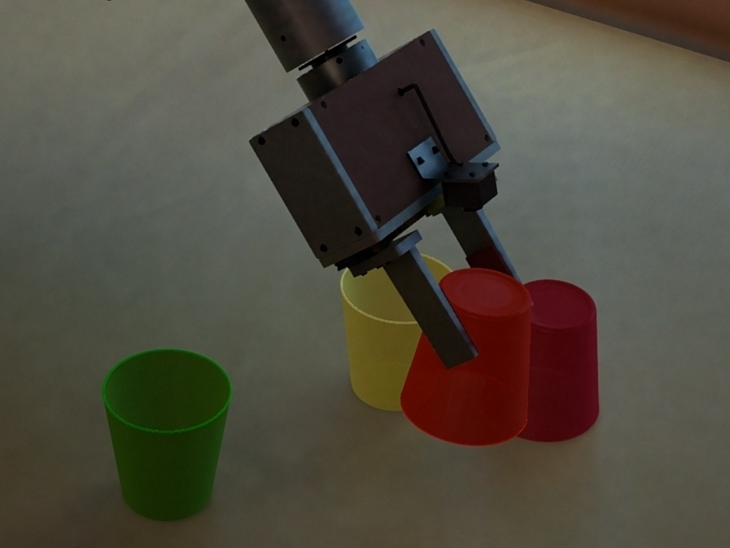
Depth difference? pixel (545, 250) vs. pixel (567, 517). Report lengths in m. 0.2 m
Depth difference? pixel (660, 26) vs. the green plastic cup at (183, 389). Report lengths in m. 0.5 m
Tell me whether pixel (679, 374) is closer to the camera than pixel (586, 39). yes
